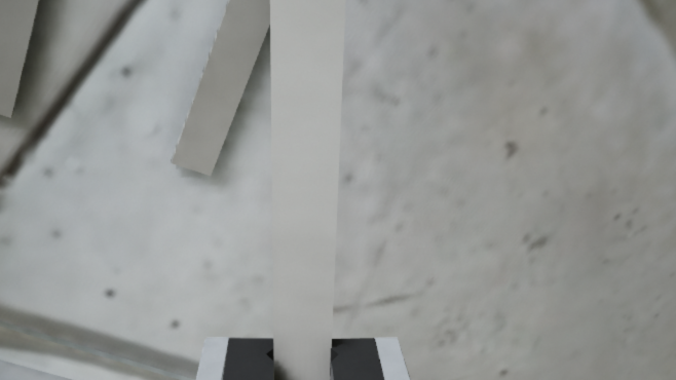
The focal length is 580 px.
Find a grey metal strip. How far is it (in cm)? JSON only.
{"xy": [309, 156], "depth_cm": 10.0}
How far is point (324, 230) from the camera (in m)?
0.106
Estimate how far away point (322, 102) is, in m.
0.096
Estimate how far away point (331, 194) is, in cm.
10.3
